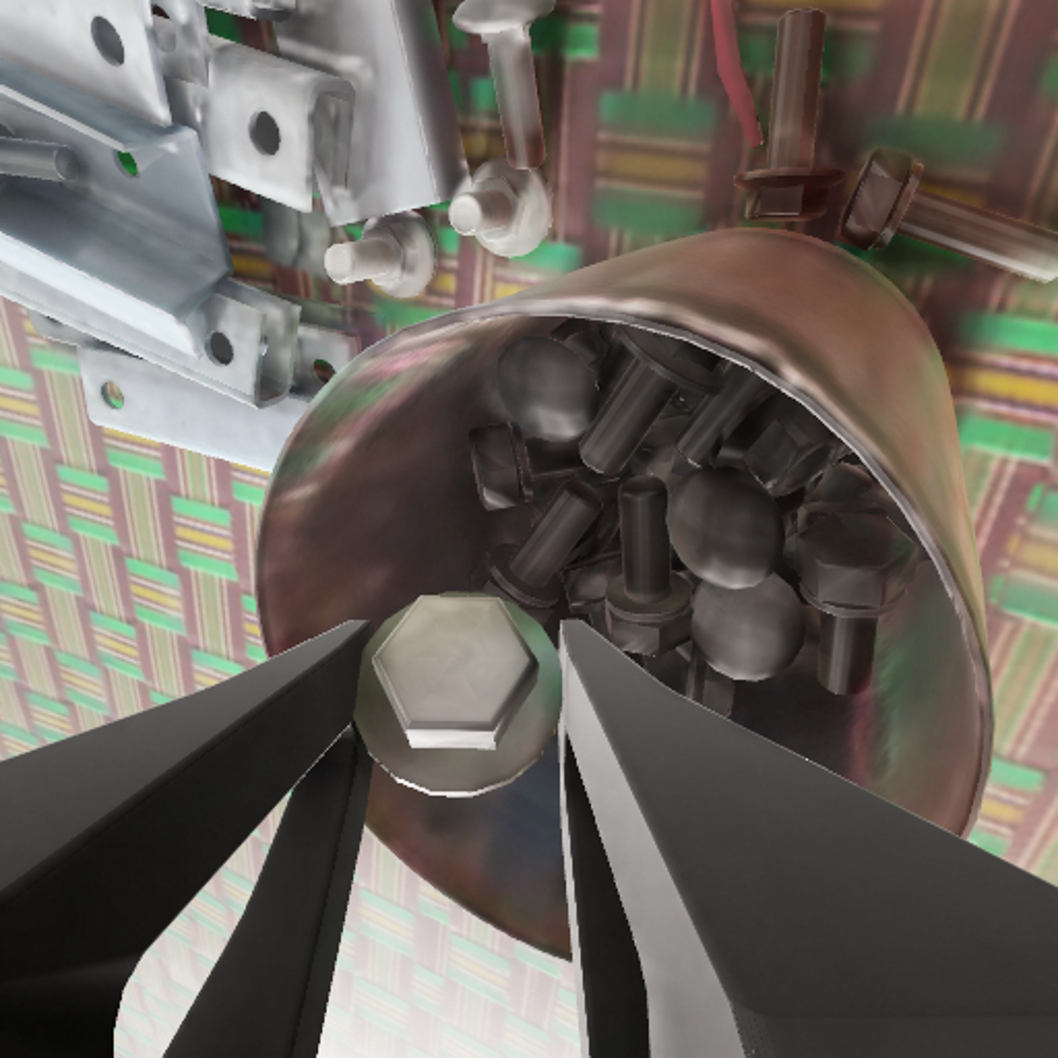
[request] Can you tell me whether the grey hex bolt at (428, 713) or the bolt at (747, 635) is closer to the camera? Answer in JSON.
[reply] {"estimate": "grey hex bolt"}
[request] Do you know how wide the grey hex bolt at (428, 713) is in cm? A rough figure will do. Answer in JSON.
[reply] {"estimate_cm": 2}
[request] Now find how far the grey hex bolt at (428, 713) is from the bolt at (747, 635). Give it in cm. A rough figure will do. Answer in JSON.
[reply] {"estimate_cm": 10}
